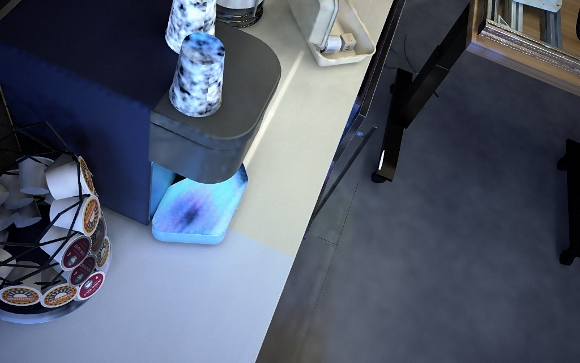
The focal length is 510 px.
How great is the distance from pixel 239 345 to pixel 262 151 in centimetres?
38.0

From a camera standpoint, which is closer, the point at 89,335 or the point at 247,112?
the point at 247,112

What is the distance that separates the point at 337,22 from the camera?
126.5 centimetres

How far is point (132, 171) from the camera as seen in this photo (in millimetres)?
737

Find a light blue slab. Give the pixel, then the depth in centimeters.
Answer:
[166,238], 85.7 centimeters

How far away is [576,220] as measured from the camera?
2145 millimetres

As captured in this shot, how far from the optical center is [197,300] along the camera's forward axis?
32.92 inches

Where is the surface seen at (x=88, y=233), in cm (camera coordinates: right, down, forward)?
(-25.5, 6.5, 64.3)

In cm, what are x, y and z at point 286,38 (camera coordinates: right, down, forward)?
(-0.9, -33.3, 119.3)

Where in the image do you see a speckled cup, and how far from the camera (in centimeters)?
[199,66], 55.5 centimeters

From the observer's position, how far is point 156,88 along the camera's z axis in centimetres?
62.4

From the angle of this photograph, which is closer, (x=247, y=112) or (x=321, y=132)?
(x=247, y=112)

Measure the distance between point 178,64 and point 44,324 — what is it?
45.8 centimetres

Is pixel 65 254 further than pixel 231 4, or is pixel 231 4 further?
pixel 231 4

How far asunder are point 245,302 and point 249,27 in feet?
2.124

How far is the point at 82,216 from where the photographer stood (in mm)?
624

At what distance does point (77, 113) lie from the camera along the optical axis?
66.5 cm

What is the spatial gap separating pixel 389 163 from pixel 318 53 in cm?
99.5

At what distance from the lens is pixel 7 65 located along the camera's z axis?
63.2 centimetres
